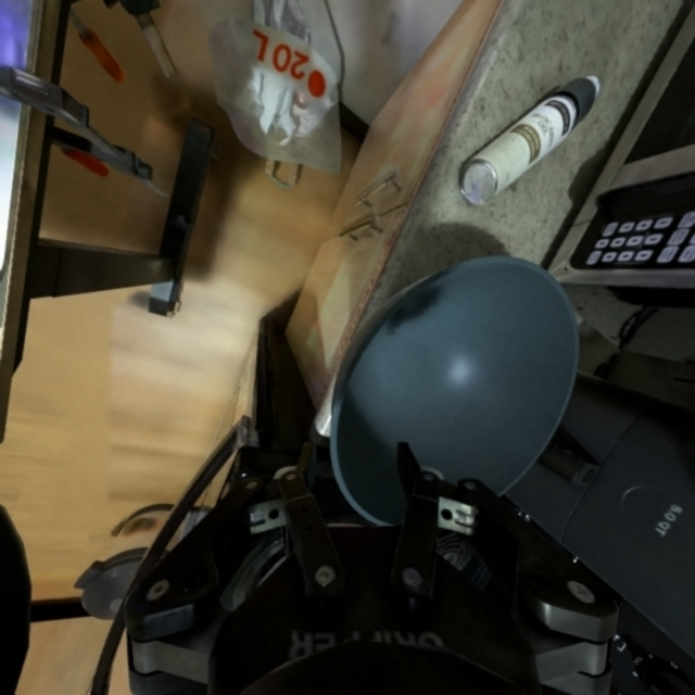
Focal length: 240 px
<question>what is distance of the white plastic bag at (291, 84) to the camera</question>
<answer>27.1 inches</answer>
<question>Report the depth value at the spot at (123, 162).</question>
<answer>11.5 inches</answer>
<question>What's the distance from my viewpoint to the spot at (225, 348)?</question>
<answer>42.2 inches</answer>
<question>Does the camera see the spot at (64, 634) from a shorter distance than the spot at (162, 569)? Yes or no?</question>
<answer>No</answer>
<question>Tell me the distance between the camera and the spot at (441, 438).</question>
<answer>14.1 inches</answer>
